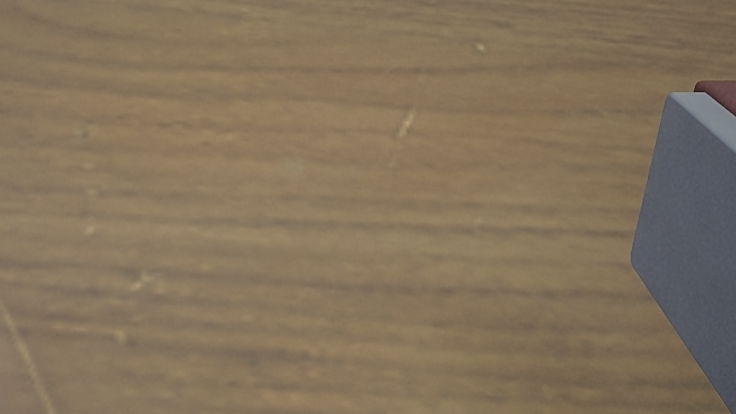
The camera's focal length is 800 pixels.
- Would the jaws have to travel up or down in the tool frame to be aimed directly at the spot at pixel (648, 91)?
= down
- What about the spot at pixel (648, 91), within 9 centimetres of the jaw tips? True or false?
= false
